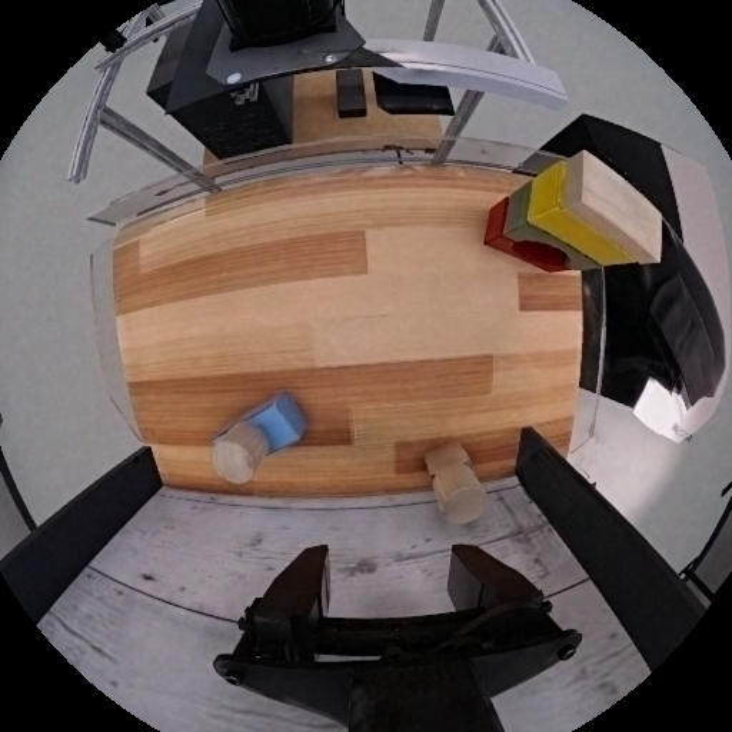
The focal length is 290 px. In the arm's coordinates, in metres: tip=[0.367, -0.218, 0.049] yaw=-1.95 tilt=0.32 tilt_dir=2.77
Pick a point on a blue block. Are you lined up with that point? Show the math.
Blue block: pixel (282, 415)
Where the gripper would land: (379, 453)
Offset right in the picture ≈ -0.062 m
Offset up in the picture ≈ 0.041 m
Picture right, in the arm's axes = (cos(yaw), sin(yaw)) = (cos(-1.95), sin(-1.95)) = (-0.370, -0.929)
Picture up, in the arm's axes = (-sin(yaw), cos(yaw)) = (0.929, -0.370)
Move = offset right * picture right + offset up * picture up = -0.062 * (-0.370, -0.929) + 0.041 * (0.929, -0.370) = (0.061, 0.042) m
New position = tip + move = (0.367, -0.218) + (0.061, 0.042) = (0.428, -0.176) m
Length of the move = sqrt(0.061^2 + 0.042^2) = 0.074 m
Lined up (within 0.02 m)? 0.074 >= 0.02, so no
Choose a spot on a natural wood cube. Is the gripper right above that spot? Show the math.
Natural wood cube: pixel (449, 453)
Where the gripper would land: (379, 453)
Offset right in the picture ≈ 0.049 m
Offset up in the picture ≈ 0.006 m
Picture right, in the arm's axes = (cos(yaw), sin(yaw)) = (cos(-1.95), sin(-1.95)) = (-0.370, -0.929)
Picture up, in the arm's axes = (-sin(yaw), cos(yaw)) = (0.929, -0.370)
Move = offset right * picture right + offset up * picture up = 0.049 * (-0.370, -0.929) + 0.006 * (0.929, -0.370) = (-0.013, -0.048) m
New position = tip + move = (0.367, -0.218) + (-0.013, -0.048) = (0.354, -0.266) m
Length of the move = sqrt((-0.013)^2 + (-0.048)^2) = 0.050 m
Lined up (within 0.02 m)? 0.050 >= 0.02, so no
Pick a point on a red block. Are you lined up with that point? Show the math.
Red block: pixel (496, 220)
Where the gripper would land: (379, 453)
Offset right in the picture ≈ 0.074 m
Offset up in the picture ≈ 0.166 m
Picture right, in the arm's axes = (cos(yaw), sin(yaw)) = (cos(-1.95), sin(-1.95)) = (-0.370, -0.929)
Picture up, in the arm's axes = (-sin(yaw), cos(yaw)) = (0.929, -0.370)
Move = offset right * picture right + offset up * picture up = 0.074 * (-0.370, -0.929) + 0.166 * (0.929, -0.370) = (0.127, -0.130) m
New position = tip + move = (0.367, -0.218) + (0.127, -0.130) = (0.494, -0.348) m
Length of the move = sqrt(0.127^2 + (-0.130)^2) = 0.182 m
Lined up (within 0.02 m)? 0.182 >= 0.02, so no
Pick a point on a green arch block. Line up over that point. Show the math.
Green arch block: pixel (575, 260)
Where the gripper would land: (379, 453)
Offset right in the picture ≈ 0.117 m
Offset up in the picture ≈ 0.141 m
Picture right, in the arm's axes = (cos(yaw), sin(yaw)) = (cos(-1.95), sin(-1.95)) = (-0.370, -0.929)
Picture up, in the arm's axes = (-sin(yaw), cos(yaw)) = (0.929, -0.370)
Move = offset right * picture right + offset up * picture up = 0.117 * (-0.370, -0.929) + 0.141 * (0.929, -0.370) = (0.088, -0.161) m
New position = tip + move = (0.367, -0.218) + (0.088, -0.161) = (0.455, -0.379) m
Length of the move = sqrt(0.088^2 + (-0.161)^2) = 0.183 m
Lined up before the move (within 0.02 m)? 0.183 >= 0.02, so no
